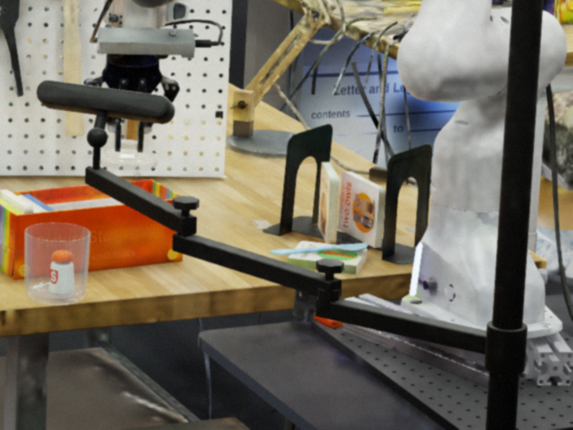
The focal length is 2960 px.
- Guess how far the white book @ (353, 206) is from the lens. Use meters. Roughly is fine. Just the number.
= 4.4
- What's the z-distance of the black bookend @ (299, 148) from the camera (meters)? Roughly is fine. Just the number.
= 4.4
- Would a 0.1 m slot accommodate the clear cup @ (64, 285) widthwise? Yes or no?
= yes
